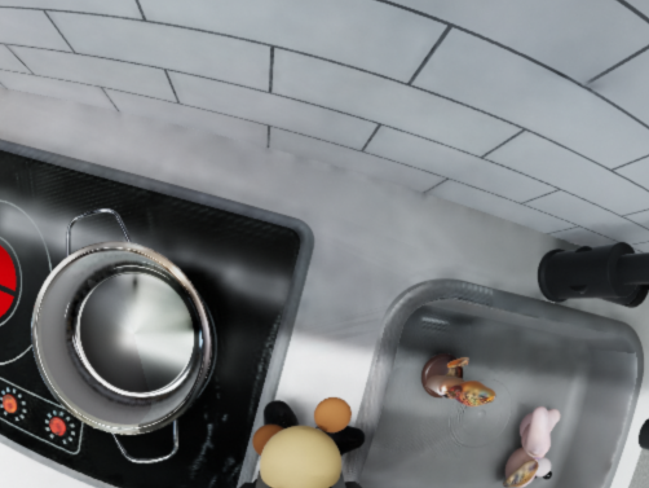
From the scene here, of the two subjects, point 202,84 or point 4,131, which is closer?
point 202,84

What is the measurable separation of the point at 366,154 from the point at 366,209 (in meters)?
0.040

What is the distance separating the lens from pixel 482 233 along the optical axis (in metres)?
0.254

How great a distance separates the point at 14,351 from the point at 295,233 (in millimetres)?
191

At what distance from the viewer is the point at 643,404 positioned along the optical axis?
0.265 metres

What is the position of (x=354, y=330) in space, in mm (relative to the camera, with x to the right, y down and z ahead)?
(18, 50, 235)

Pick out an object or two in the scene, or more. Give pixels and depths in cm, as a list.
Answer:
- silver metal pot (111, 321): 20.9 cm
- yellow toy (288, 453): 13.0 cm

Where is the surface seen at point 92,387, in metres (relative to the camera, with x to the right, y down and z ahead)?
(-0.130, 0.084, 0.199)

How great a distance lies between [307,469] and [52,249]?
0.626 feet

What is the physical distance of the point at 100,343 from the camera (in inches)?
8.11

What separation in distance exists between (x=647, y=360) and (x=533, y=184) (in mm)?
229

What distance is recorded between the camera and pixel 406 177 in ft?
0.764

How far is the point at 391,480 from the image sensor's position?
28.4cm

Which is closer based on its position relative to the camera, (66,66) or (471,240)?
(66,66)

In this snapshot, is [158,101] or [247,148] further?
[247,148]

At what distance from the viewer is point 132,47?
0.479 feet

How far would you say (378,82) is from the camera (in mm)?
141

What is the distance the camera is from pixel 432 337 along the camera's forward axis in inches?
11.85
